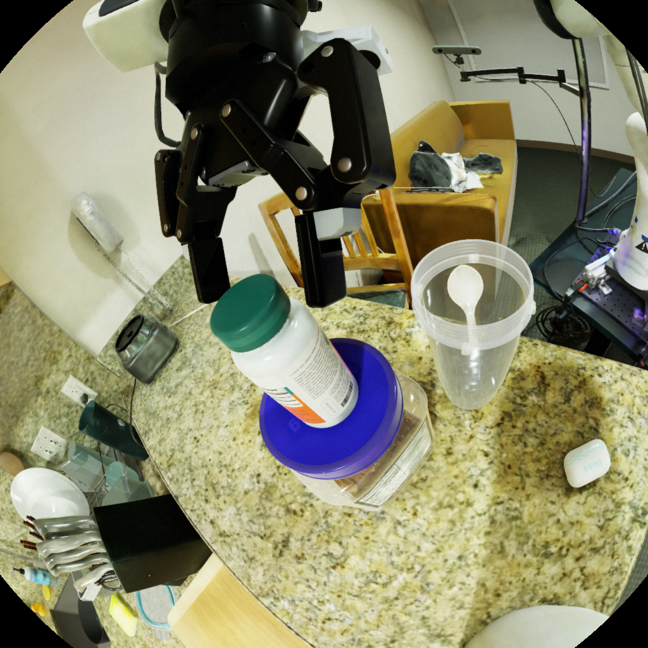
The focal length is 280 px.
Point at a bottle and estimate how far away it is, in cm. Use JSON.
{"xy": [305, 371], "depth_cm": 14.0}
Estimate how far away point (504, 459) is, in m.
0.25
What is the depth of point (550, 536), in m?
0.17
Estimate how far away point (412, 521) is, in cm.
25.1
